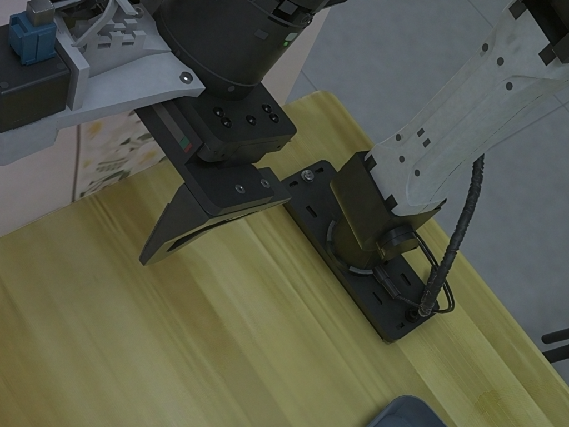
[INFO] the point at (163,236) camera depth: 36.0 cm
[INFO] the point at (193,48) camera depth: 32.4 cm
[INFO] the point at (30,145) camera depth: 29.8 cm
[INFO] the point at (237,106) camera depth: 34.7 cm
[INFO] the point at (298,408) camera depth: 69.8 cm
